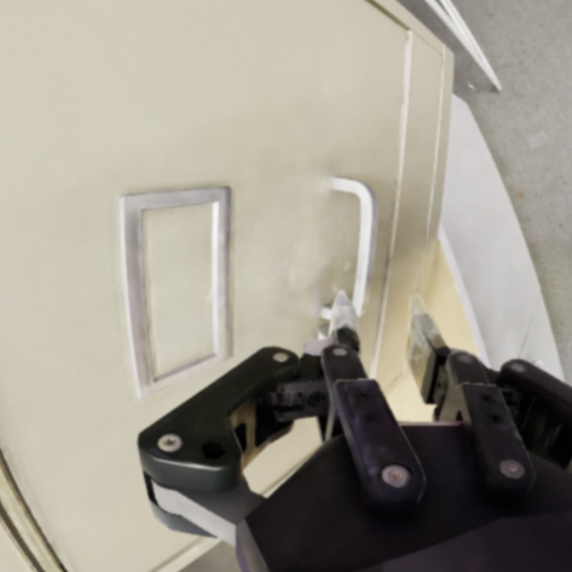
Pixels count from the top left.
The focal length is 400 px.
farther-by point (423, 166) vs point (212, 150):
18.1 cm.
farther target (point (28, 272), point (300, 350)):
Point (300, 350).
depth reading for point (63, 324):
13.0 cm.
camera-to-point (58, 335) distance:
13.0 cm.
